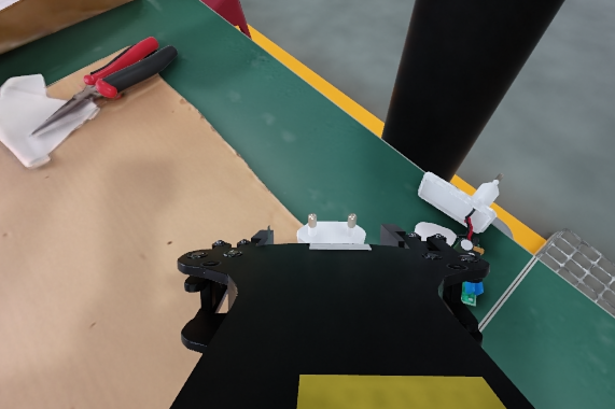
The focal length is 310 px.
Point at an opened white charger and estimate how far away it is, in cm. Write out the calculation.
Pixel: (432, 193)
Opposite edges: (430, 204), (496, 216)
Span in pixels = √((496 - 430)² + (216 - 204)²) = 67 px
True span ≈ 5.1 cm
Distance = focal length × true span / span in pixels = 310 × 5.1 / 67 = 23.6 cm
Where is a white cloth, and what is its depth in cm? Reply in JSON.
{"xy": [17, 113], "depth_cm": 30.7}
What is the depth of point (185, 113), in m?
0.31
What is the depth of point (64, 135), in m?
0.30
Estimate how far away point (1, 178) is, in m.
0.27
